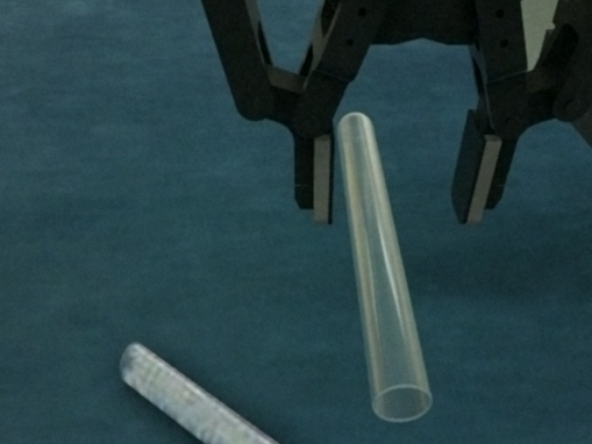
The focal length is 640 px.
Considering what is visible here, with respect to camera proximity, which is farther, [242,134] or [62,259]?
[242,134]

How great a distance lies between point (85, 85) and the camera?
0.44 m

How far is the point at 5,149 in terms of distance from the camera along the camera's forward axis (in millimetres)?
372

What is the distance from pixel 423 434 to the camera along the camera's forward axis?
8.77 inches

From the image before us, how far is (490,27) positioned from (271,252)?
0.495 feet

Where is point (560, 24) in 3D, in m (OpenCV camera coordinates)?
(0.086, -0.064, 0.212)

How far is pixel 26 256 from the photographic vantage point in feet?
0.98

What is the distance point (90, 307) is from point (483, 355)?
164 millimetres

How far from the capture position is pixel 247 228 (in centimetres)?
31.6

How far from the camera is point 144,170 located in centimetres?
35.7

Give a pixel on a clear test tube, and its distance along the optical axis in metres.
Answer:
(393,314), 0.240 metres

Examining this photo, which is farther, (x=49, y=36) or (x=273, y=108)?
(x=49, y=36)

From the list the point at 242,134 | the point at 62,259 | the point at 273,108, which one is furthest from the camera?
the point at 242,134

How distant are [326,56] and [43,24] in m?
0.40

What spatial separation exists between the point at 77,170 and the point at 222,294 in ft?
0.43

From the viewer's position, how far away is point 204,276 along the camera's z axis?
28.9 cm

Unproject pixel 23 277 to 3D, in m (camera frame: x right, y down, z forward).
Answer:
(-0.121, 0.025, 0.287)

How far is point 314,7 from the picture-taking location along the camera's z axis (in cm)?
55.8
